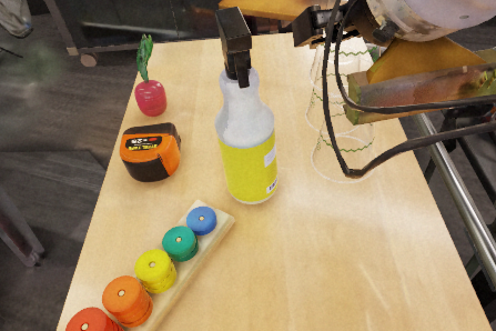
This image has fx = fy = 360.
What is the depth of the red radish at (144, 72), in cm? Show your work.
Real size: about 11.0 cm
Edges: (138, 47), (155, 116)
Size in the image = sqrt((155 - 138)^2 + (116 - 47)^2) = 71 px
Distance from the camera = focal length * real size / size in the image = 360 * 11.0 / 71 = 55.8 cm
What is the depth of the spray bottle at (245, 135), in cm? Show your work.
Real size: about 6.5 cm
Edges: (217, 137), (274, 134)
Size in the image = sqrt((274 - 217)^2 + (137 - 134)^2) = 57 px
Distance from the camera = focal length * real size / size in the image = 360 * 6.5 / 57 = 41.1 cm
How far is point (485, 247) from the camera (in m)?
0.451
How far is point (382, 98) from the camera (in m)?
0.285
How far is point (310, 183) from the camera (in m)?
0.501
